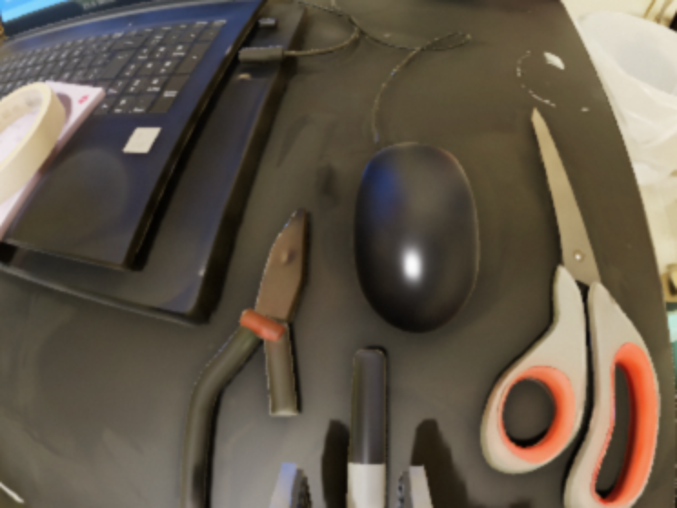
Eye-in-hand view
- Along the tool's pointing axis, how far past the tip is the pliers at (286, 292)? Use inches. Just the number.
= 3.2
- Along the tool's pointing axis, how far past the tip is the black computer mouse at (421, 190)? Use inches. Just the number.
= 3.6
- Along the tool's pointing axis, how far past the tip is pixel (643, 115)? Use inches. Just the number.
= 9.2
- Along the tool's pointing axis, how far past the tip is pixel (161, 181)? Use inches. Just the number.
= 4.0
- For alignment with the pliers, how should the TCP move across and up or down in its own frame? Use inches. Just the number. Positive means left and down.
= 1.3, -1.1
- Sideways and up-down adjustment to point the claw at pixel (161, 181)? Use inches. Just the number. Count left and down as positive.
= 3.9, -3.0
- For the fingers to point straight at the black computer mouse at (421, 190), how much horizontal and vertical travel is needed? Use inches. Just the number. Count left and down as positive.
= -1.1, -2.8
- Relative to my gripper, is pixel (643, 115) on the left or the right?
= right
